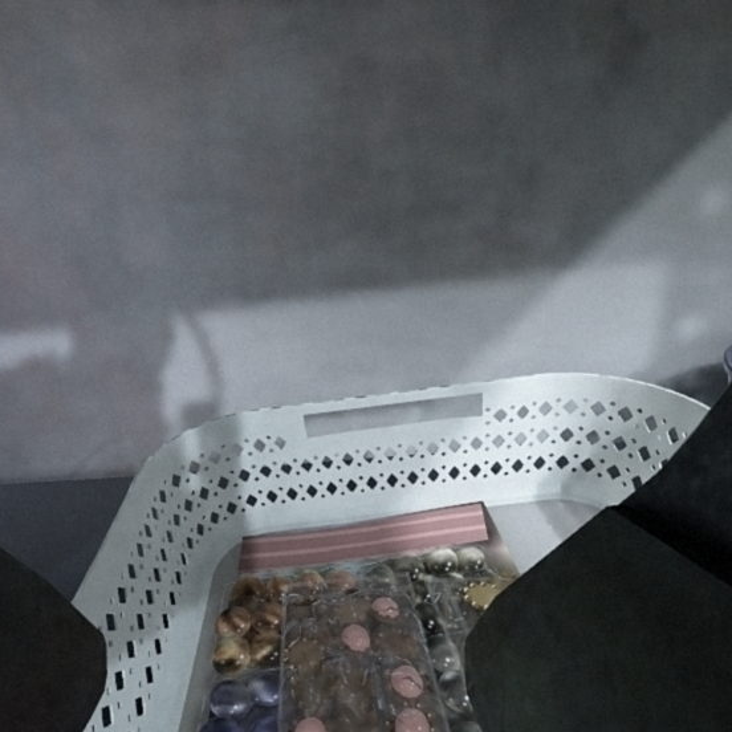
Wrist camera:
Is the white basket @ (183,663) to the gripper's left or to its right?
left
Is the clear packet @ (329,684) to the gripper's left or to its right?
right
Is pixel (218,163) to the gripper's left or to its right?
left
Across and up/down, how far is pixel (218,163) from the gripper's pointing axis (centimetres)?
4.6 to the left, 16.4 up
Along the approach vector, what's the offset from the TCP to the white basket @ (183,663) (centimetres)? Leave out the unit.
11.0
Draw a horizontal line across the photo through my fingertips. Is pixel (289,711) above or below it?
below
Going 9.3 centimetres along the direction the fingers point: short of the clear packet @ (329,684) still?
no
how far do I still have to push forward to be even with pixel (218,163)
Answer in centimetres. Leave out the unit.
18.7
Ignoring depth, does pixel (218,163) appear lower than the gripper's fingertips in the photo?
no
